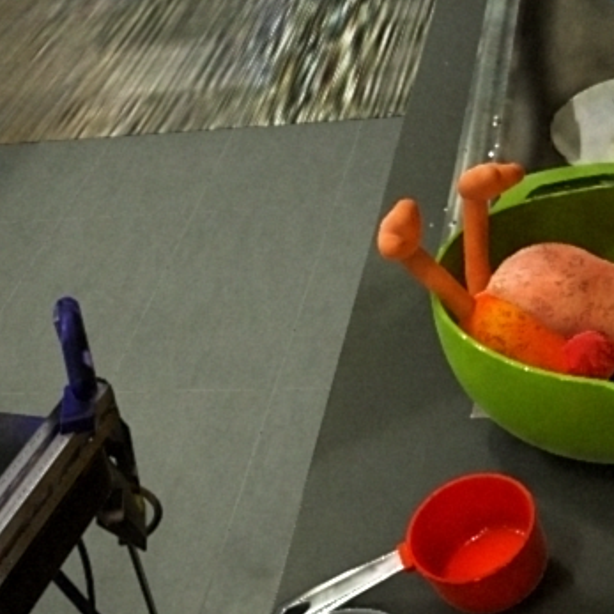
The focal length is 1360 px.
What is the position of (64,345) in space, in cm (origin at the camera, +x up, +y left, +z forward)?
(-2.3, 14.2, 79.6)

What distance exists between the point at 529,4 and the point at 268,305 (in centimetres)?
128.1

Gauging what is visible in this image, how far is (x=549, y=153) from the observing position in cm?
124.8

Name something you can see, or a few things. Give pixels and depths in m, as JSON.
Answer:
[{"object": "red measuring cup", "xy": [492, 538], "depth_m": 0.662}]

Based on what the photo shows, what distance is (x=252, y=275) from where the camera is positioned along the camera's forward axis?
2.57m

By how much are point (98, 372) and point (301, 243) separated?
49.8cm

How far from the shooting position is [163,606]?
1886 mm

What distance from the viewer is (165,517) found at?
2.04m

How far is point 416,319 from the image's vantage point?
2.771 ft

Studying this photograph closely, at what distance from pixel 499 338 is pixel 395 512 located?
0.10m

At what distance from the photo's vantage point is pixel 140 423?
2.24 m

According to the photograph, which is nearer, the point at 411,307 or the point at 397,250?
the point at 397,250

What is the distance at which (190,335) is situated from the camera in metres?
2.44

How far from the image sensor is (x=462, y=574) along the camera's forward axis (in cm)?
65.4

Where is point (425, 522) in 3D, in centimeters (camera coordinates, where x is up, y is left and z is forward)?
(-10.3, -5.7, 65.4)

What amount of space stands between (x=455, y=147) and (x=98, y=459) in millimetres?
389

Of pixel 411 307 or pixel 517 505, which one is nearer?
pixel 517 505
